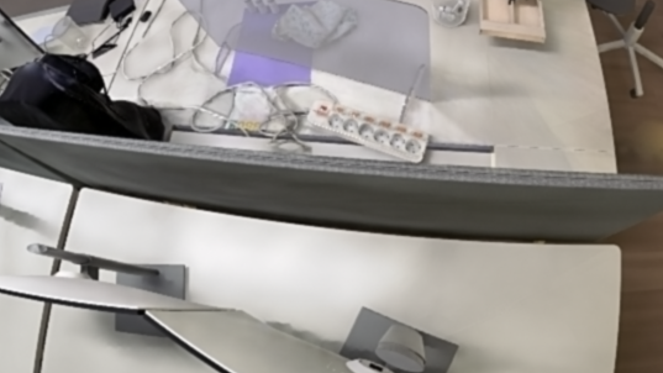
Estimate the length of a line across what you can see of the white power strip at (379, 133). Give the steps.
Actual size: about 34.0 cm
Edge pixels: (303, 108), (425, 149)
Size in pixels = sqrt((425 - 303)^2 + (149 - 108)^2) = 129 px
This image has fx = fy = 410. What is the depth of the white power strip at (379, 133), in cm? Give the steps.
Distance = focal length * actual size / size in pixels = 410 * 34.0 / 129 = 108.1 cm
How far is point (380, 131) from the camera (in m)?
1.02
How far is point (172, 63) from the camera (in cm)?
130.4
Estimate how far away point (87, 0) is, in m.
1.55
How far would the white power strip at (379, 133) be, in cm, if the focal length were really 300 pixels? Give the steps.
Distance = focal length * actual size / size in pixels = 300 * 34.0 / 129 = 79.1 cm
